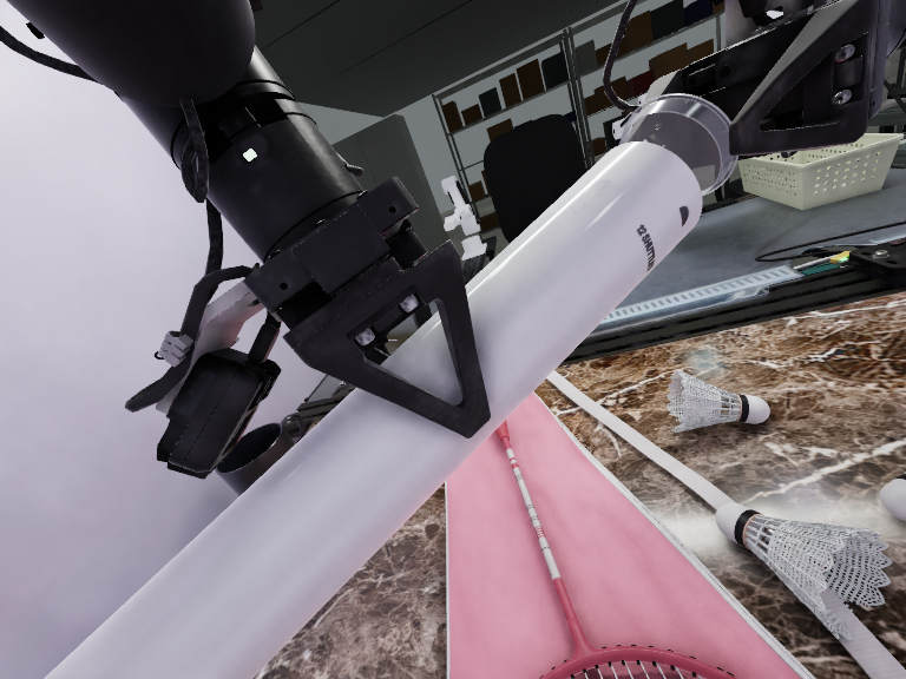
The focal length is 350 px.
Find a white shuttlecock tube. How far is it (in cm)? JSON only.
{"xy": [369, 462], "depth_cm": 14.8}
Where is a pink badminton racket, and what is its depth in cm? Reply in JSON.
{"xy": [624, 656], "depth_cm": 19.5}
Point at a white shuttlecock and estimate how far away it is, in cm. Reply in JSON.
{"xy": [750, 525], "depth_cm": 24.4}
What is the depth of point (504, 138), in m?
1.70
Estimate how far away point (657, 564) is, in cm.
23.7
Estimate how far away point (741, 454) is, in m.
0.31
